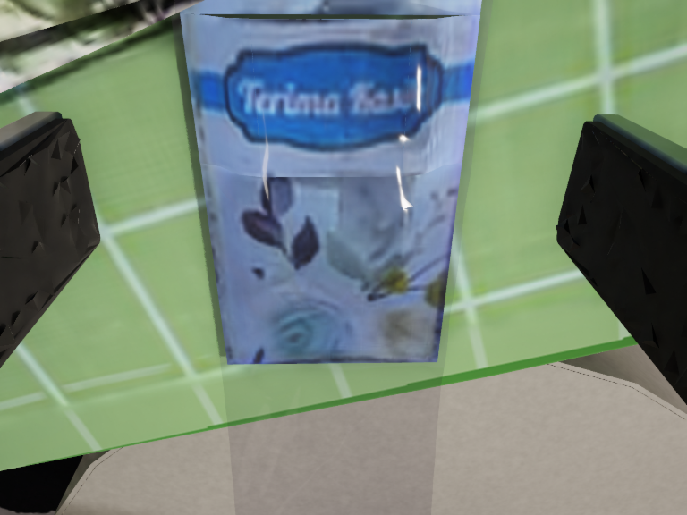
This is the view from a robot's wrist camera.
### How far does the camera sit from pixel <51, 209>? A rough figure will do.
Approximately 3 inches

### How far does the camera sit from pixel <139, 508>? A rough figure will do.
Approximately 13 inches

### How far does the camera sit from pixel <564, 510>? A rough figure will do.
Approximately 13 inches

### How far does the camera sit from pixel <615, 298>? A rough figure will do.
Approximately 3 inches

